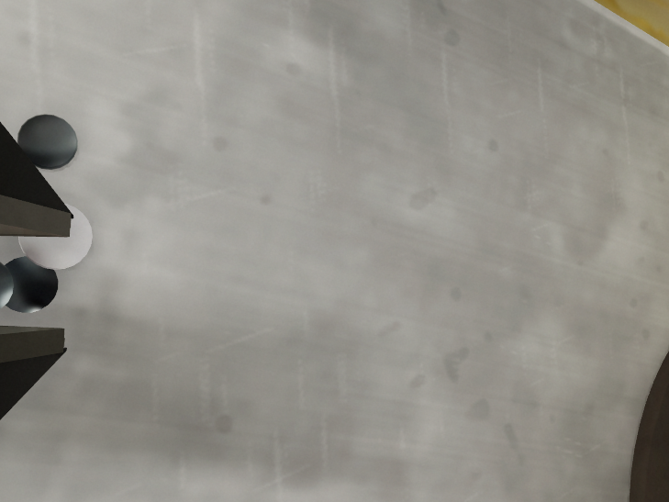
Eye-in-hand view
How far back from the lens is the dark disc @ (27, 296)? Answer: 0.174m.
How far does the spot at pixel (2, 304) lie from the point of view of this shot? Answer: 0.168m.
Report the depth value at the spot at pixel (49, 273). Answer: 0.176m.
Which is farther from the spot the photo was taken from, the spot at pixel (41, 373) or the spot at pixel (649, 477)? Answer: The spot at pixel (649, 477).
I'd like the distance from the camera to the spot at pixel (49, 279). Answer: 0.176m.
is the spot at pixel (668, 498) closer than 0.5m to the camera Answer: Yep.
distance camera the spot at pixel (86, 230) Answer: 0.180m.
What's the straight distance from the dark disc @ (27, 296) over to the spot at pixel (49, 273)? Answer: 0.008m.
